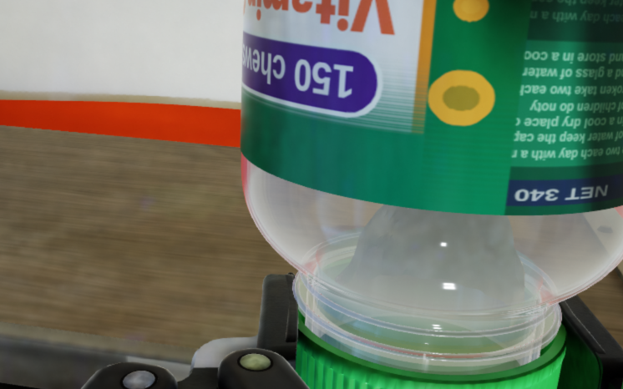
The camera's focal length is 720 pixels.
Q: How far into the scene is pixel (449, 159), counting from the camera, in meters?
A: 0.105
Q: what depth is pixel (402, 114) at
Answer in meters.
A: 0.105
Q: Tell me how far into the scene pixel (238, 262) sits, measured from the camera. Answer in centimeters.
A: 30.5
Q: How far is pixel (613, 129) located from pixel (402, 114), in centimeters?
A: 3.2
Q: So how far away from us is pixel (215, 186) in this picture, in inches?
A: 16.2
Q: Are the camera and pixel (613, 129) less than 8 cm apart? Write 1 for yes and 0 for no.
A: 0
